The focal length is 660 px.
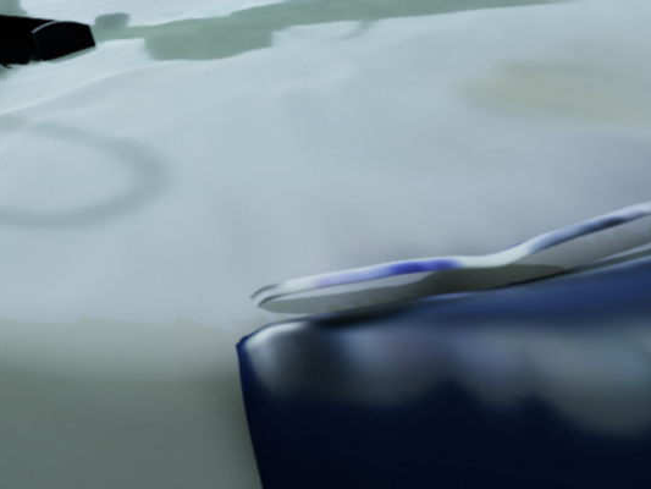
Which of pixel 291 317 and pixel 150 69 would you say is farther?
pixel 150 69

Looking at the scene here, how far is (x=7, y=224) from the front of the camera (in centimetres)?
27.2

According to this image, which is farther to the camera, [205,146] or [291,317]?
[205,146]

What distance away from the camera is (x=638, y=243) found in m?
0.213

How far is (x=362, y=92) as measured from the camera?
1.186ft

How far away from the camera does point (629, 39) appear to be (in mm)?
407

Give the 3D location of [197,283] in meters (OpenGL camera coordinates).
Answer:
(-0.041, -0.012, -0.213)

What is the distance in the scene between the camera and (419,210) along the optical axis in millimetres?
235

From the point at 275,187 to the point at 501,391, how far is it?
136mm

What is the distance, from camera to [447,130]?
29.9cm

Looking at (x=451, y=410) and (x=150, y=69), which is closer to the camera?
(x=451, y=410)

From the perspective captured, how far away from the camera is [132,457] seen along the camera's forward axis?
207mm

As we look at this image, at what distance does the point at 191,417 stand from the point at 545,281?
11.1 centimetres

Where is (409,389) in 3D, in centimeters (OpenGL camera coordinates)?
(2.1, -3.6, -16.6)

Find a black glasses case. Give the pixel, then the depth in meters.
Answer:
(5, 44), 0.631 meters

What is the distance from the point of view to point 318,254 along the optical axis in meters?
0.215

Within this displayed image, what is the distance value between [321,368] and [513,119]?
0.178 m

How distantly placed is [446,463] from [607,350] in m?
0.051
